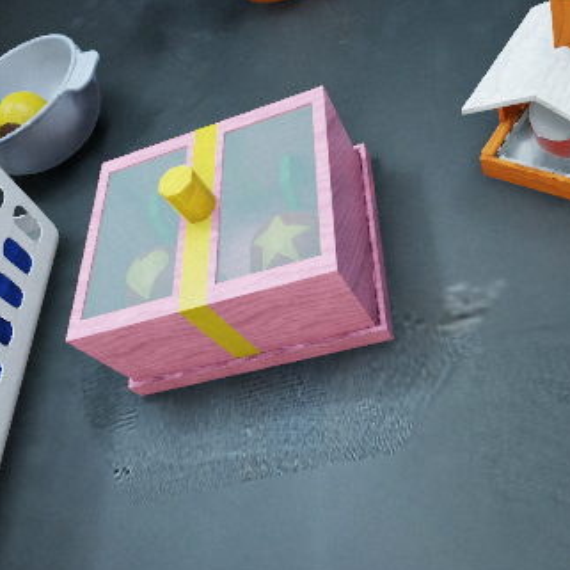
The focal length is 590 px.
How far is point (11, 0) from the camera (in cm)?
68.5
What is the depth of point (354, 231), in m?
0.291
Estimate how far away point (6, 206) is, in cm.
36.8
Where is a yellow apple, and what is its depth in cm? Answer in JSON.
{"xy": [6, 109], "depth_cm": 44.3}
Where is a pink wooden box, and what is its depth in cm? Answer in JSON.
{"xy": [309, 350], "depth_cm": 29.6}
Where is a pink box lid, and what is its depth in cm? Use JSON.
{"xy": [174, 288], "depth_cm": 27.2}
